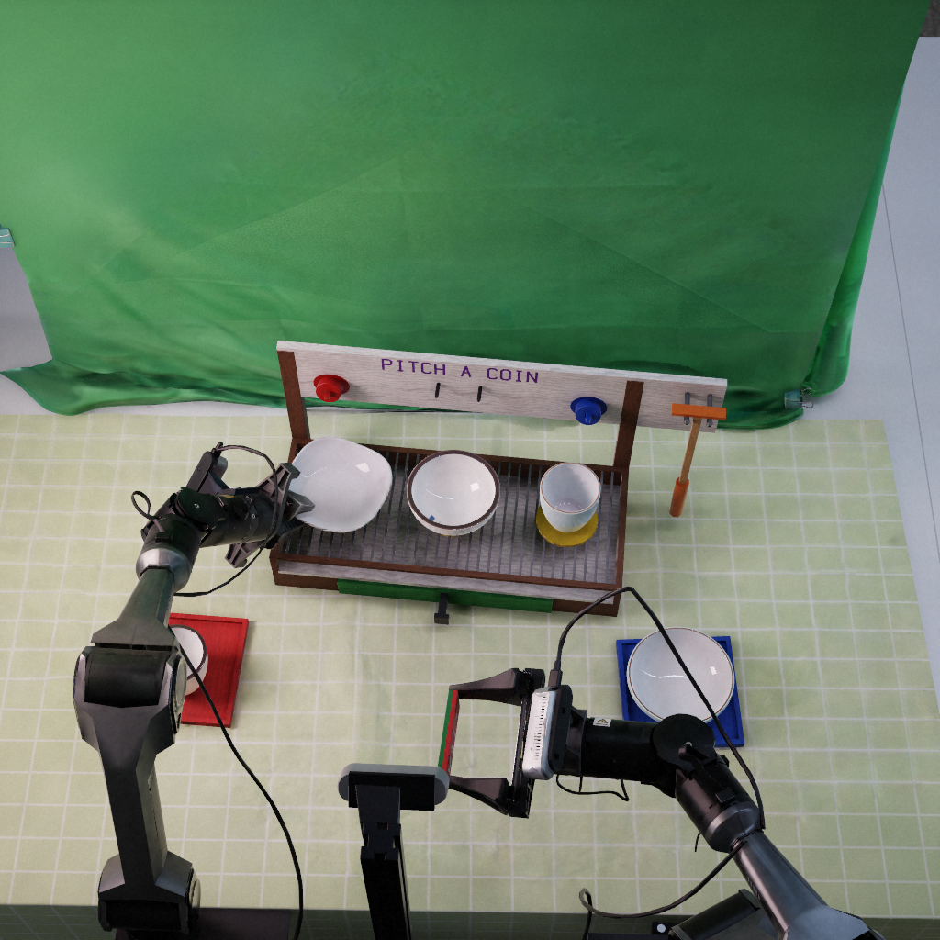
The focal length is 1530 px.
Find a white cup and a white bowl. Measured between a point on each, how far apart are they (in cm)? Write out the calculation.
White cup: pixel (558, 488), depth ≈ 188.5 cm
White bowl: pixel (453, 482), depth ≈ 190.5 cm
Difference across the image ≈ 12.9 cm
Depth difference = 190.5 − 188.5 = 2.0 cm
Distance = √(difference across the image² + depth difference²) = √(12.9² + 2.0²) = 13.1 cm
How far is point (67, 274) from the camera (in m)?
1.900
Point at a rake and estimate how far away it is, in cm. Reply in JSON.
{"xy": [699, 409], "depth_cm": 176.6}
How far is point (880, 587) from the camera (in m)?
1.931
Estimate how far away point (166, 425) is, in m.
2.054
